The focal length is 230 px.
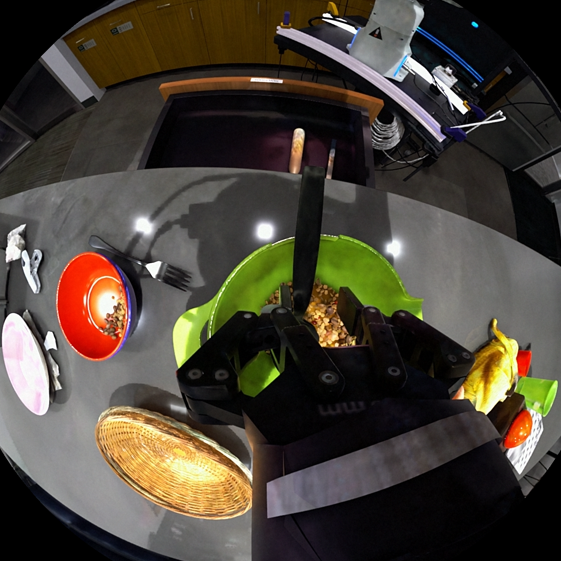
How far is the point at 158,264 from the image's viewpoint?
0.873 ft

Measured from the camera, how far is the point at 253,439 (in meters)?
0.059

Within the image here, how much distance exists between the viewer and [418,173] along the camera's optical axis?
1.283 m

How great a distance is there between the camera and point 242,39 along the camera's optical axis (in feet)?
3.069

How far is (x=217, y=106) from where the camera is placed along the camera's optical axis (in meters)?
0.397

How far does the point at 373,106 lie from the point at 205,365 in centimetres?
55.8

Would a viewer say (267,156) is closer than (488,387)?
No

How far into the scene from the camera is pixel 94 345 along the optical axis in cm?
23.3

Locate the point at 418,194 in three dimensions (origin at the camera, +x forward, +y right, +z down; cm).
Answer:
(127.2, 94.3, -58.8)

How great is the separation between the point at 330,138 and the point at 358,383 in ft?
1.627

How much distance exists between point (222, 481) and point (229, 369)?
0.322 meters

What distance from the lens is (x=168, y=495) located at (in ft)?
0.645

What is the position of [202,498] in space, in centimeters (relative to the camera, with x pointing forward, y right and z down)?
(21.2, -11.8, 32.8)

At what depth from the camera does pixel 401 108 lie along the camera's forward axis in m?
0.380

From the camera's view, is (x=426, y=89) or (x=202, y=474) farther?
(x=426, y=89)

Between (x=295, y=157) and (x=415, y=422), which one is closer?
(x=415, y=422)

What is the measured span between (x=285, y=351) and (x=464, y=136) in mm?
591
